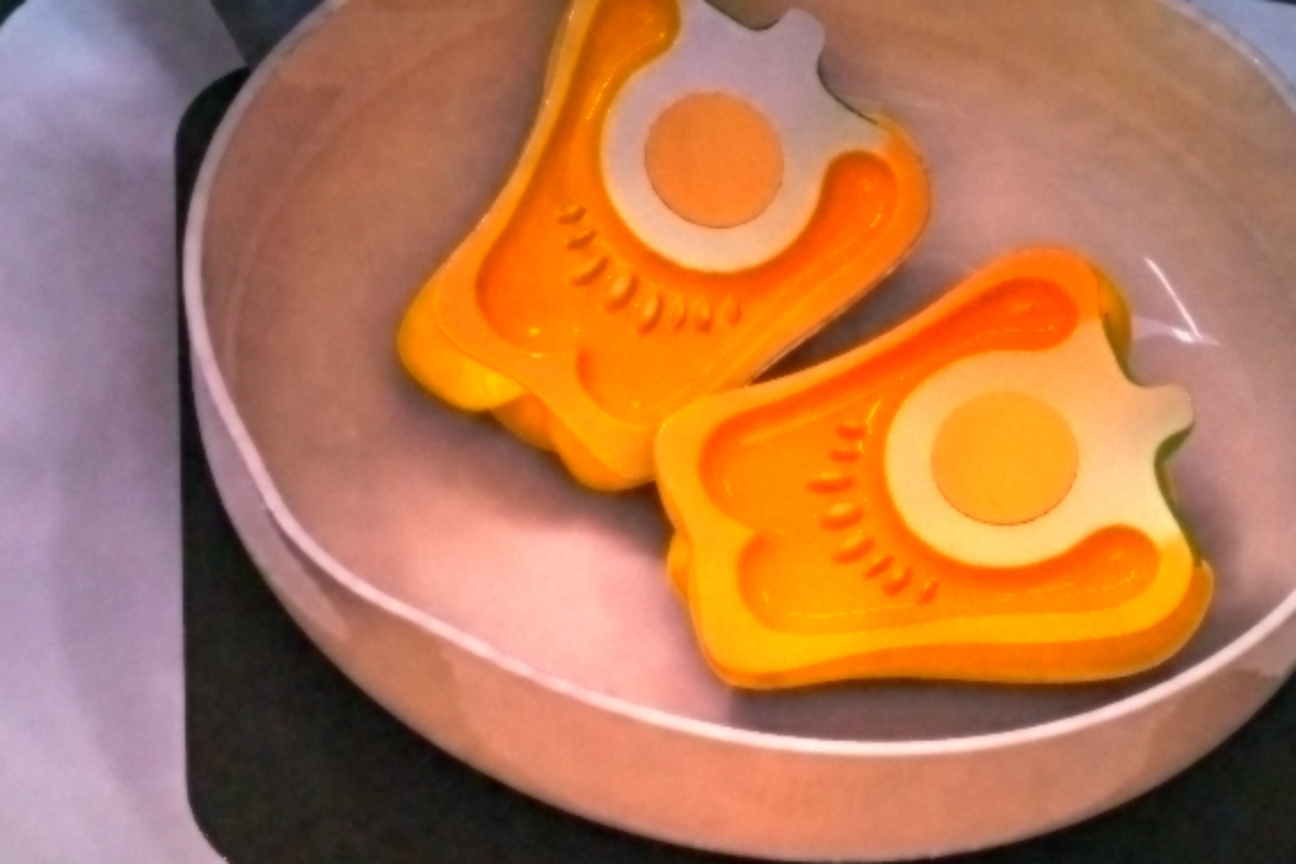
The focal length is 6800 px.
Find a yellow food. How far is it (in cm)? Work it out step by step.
Position in the image: (734, 243)
Endpoints: (564, 464), (802, 11)
Span in the image = √((802 − 564)² + (464 − 11)²) = 512 px
Real span ≈ 5.3 cm
Distance = focal length × real span / span in the image = 6800 × 5.3 / 512 = 70.4 cm
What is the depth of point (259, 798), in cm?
63.4
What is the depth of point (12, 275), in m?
0.677
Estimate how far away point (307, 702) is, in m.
0.643
